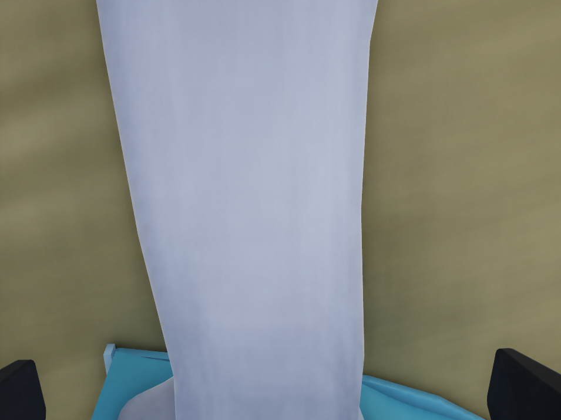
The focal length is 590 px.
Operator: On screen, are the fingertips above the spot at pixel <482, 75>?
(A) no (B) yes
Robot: A
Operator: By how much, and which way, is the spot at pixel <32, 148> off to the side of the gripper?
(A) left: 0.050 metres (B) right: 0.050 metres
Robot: A
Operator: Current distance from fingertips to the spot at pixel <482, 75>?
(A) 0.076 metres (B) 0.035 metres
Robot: A
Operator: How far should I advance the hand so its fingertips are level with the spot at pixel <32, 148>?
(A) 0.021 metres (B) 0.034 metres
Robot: B
